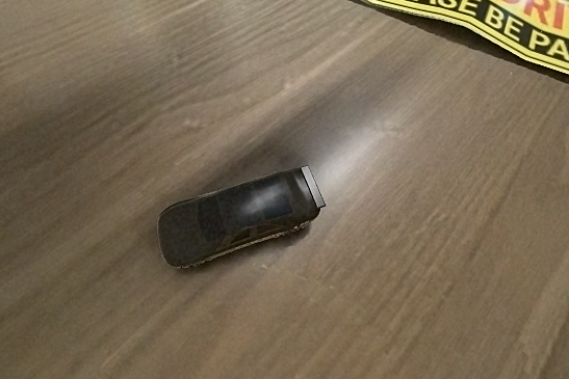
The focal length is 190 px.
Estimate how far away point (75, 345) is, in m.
0.08
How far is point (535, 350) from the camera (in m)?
0.09
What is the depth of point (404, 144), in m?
0.12
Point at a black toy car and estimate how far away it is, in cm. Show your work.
Position in the image: (181, 231)
Edges: (159, 243), (318, 188)
Size in the image = √((318 - 159)² + (243 - 188)²) = 168 px
Real size ≈ 7.2 cm
Depth = focal length × real size / size in the image = 190 × 7.2 / 168 = 8.1 cm
